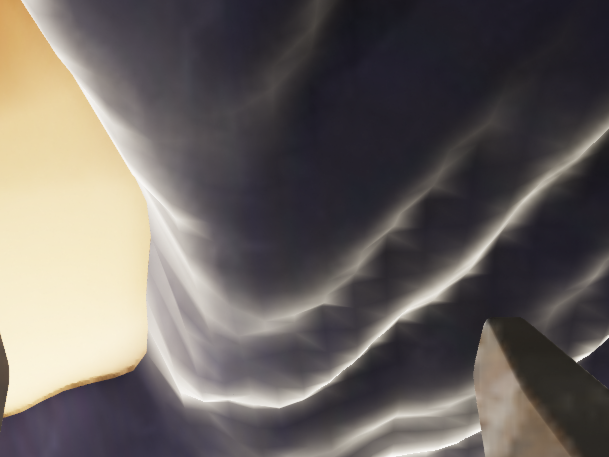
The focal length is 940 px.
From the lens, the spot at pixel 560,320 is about 14 cm away.
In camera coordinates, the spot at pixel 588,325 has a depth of 14 cm.
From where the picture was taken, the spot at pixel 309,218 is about 10 cm away.
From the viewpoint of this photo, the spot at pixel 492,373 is 10 cm away.
